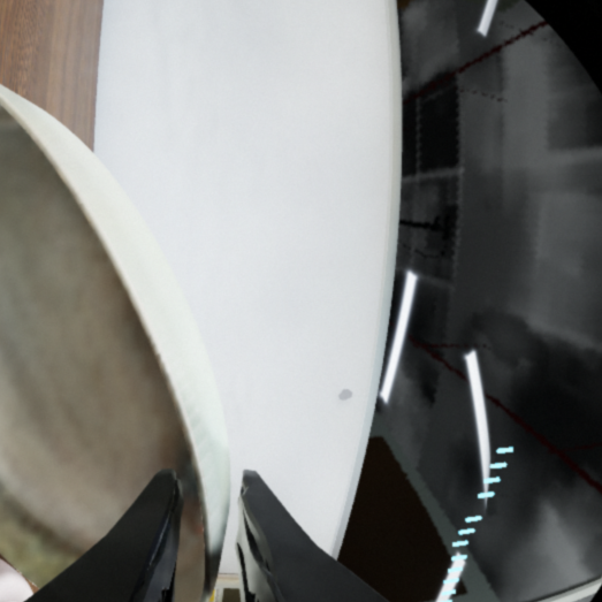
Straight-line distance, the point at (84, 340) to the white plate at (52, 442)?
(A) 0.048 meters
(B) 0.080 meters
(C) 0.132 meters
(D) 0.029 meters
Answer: (A) 0.048 meters
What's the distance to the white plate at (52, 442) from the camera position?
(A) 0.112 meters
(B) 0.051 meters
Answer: (A) 0.112 meters
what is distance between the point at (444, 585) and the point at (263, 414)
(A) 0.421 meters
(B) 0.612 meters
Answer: (B) 0.612 meters
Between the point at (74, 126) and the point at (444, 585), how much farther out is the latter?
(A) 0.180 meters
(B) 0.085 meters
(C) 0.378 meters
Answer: (C) 0.378 meters
